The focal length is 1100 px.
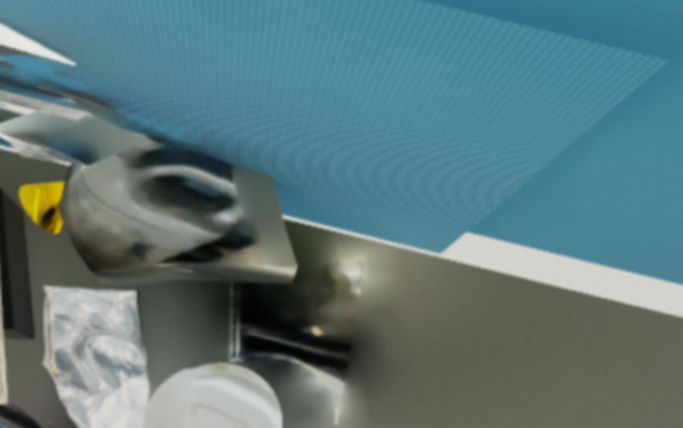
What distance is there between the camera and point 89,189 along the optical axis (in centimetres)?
103.1

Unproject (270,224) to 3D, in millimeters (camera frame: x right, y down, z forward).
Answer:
(-70, 10, 1076)

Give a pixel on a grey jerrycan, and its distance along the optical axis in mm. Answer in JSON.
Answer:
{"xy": [194, 202], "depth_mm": 1049}

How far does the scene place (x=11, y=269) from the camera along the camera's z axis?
3.563ft

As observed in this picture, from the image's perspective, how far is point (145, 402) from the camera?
1170mm

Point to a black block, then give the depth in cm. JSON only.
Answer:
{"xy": [14, 222], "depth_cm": 113.7}

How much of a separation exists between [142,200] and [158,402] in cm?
22.1

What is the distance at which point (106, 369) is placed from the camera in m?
1.160

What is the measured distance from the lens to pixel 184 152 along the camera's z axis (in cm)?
103.2

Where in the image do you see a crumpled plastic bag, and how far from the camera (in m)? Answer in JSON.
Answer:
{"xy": [97, 356], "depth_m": 1.161}

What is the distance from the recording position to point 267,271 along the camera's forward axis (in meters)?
1.128

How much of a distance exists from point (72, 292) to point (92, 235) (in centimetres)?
14.9

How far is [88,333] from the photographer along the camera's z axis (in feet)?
3.815

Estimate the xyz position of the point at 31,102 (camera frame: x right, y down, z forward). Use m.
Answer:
(-0.271, -0.097, 0.941)

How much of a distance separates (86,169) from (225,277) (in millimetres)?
217

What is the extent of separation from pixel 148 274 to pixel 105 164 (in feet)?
0.547

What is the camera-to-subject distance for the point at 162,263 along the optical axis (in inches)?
42.90
